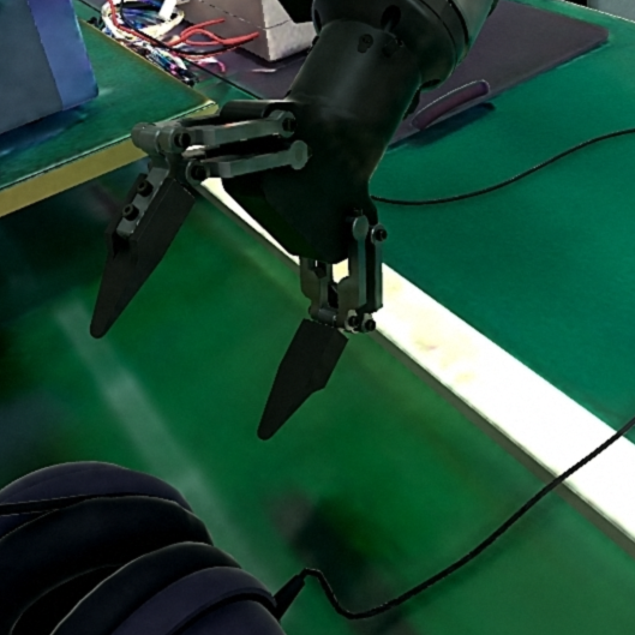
The picture puts the black headset cable seen at (533, 502) at a depth of 34.5 cm.
The distance between the camera and the spot at pixel (375, 262) comes out to 34.9 cm.
The dark headset seen at (27, 581) lies at roughly 24.7 cm from the camera.
The camera sees the spot at pixel (462, 563) at a depth of 33.5 cm.
The offset in depth of the spot at pixel (287, 220) relative to the spot at pixel (190, 588) is 7.3 cm.
Out of the spot at pixel (185, 125) and the spot at pixel (263, 615), closest to the camera is the spot at pixel (263, 615).
Seen from the camera, the spot at pixel (558, 37) lies at a depth of 70.8 cm.
The black headset cable seen at (533, 502) and the spot at pixel (287, 220) sit about 16.7 cm from each other.
